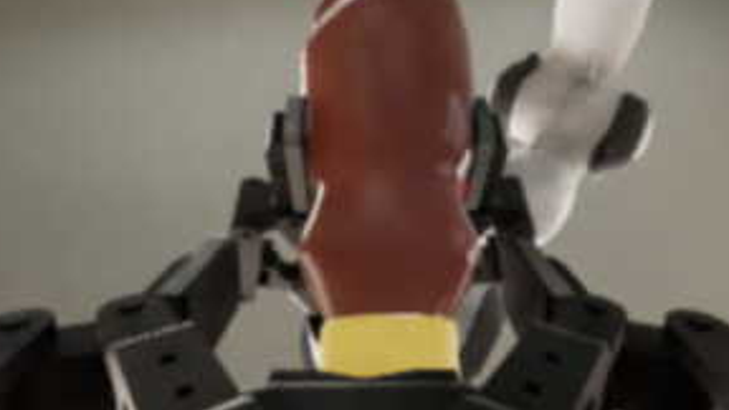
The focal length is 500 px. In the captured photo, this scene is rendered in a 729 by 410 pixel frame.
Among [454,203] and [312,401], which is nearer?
[312,401]

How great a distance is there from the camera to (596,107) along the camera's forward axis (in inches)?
23.74

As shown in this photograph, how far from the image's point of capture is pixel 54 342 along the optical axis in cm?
10.1

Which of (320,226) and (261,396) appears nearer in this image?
(261,396)

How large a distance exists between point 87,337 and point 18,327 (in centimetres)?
1.1

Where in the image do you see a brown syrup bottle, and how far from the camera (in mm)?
(380, 163), 142 mm

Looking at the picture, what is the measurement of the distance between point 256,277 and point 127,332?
11.8 cm

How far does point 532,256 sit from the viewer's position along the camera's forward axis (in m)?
0.13

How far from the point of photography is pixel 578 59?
615 mm

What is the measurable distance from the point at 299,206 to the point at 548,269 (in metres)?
0.09

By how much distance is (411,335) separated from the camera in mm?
130

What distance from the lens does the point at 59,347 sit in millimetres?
101

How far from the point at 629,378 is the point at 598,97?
0.59 meters

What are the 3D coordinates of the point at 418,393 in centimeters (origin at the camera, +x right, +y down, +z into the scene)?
(0.9, 2.9, 7.9)

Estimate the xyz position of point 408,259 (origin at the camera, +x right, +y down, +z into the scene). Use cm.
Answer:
(1.2, 1.4, 13.0)

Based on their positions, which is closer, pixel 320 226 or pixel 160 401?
pixel 160 401

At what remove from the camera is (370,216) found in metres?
0.13

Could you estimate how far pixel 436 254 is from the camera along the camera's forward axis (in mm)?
132
